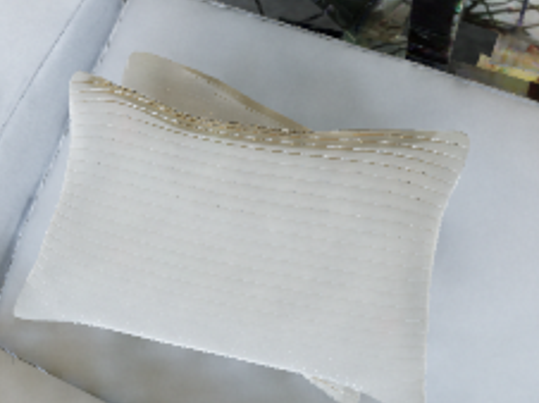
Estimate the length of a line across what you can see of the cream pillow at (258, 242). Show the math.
Real size ~ 37.0 cm
Edges: (57, 207), (431, 272)
Size in pixels = sqrt((431 - 57)**2 + (272 - 207)**2) = 380 px
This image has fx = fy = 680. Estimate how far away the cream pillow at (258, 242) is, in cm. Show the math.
Distance from the camera = focal length * real size / size in pixels = 680 * 37.0 / 380 = 66.2 cm
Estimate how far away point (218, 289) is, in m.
0.603
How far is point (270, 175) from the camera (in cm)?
62.0
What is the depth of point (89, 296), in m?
0.612
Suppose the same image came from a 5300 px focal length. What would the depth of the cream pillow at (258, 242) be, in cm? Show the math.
Distance from the camera = focal length * real size / size in pixels = 5300 * 37.0 / 380 = 516.1 cm
